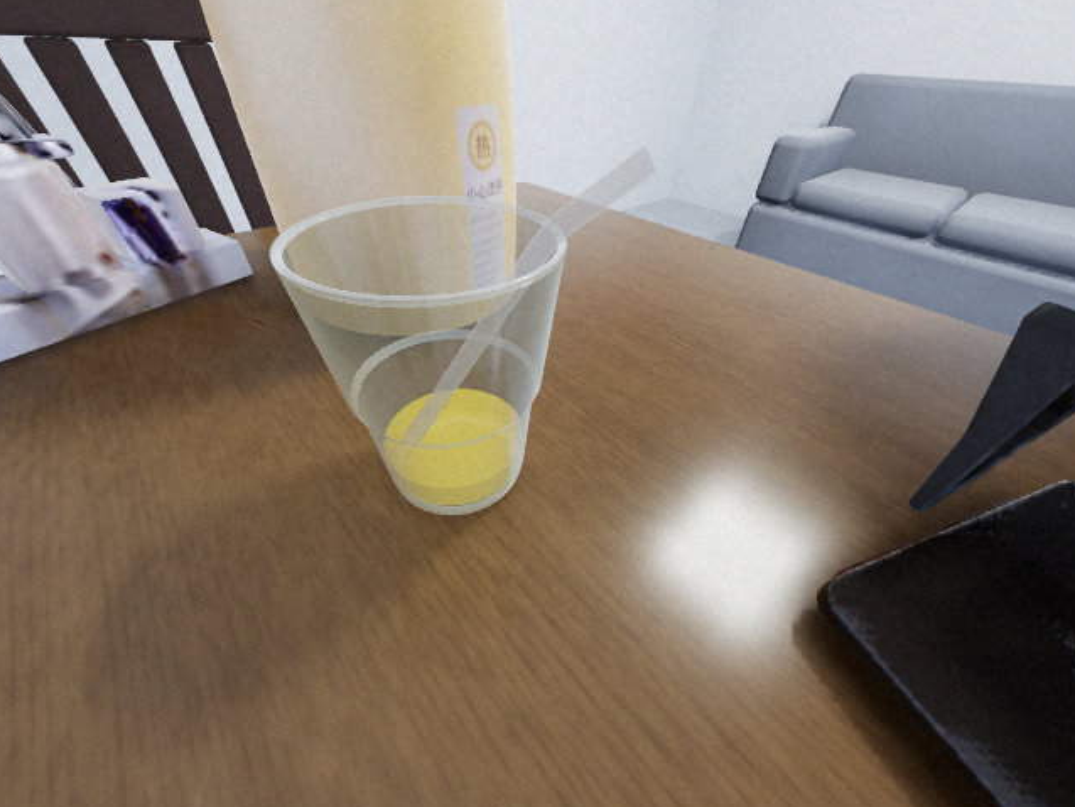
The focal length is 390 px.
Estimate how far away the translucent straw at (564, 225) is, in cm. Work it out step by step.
True size ≈ 4.5 cm
Endpoints: (513, 268), (649, 157)
Apparent size = sqrt((649 - 513)^2 + (268 - 157)^2) = 176 px
Distance from the camera = focal length * true size / apparent size = 390 * 4.5 / 176 = 10.0 cm
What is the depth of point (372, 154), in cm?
19.7
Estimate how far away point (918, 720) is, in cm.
11.2
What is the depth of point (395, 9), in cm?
17.0
